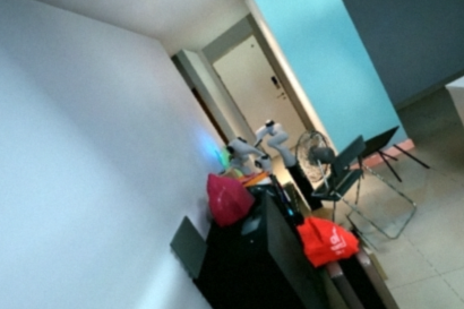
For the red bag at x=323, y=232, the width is 0.28 meters.
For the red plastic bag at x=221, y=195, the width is 0.36 meters.
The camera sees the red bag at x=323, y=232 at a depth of 1.47 meters.
